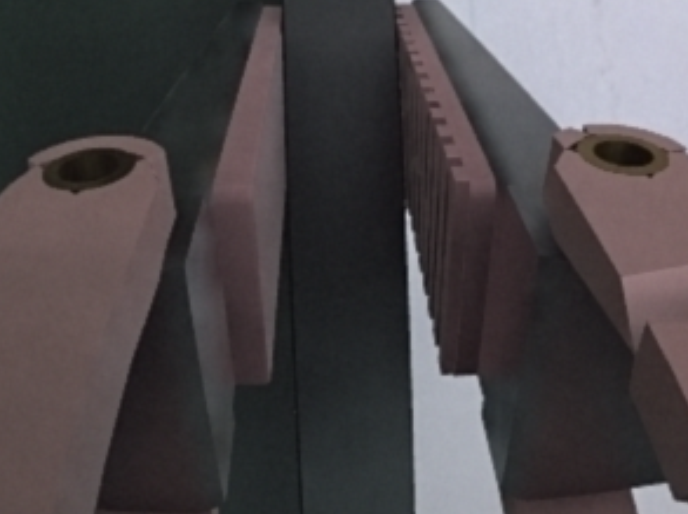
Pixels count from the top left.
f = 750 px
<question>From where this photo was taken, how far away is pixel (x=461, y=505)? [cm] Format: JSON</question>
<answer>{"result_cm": 28.4}</answer>
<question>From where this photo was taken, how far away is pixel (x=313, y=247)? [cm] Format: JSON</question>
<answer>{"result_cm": 9.1}</answer>
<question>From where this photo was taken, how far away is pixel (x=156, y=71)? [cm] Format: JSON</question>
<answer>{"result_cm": 12.5}</answer>
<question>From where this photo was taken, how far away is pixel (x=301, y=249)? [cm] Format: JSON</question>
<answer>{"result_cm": 9.1}</answer>
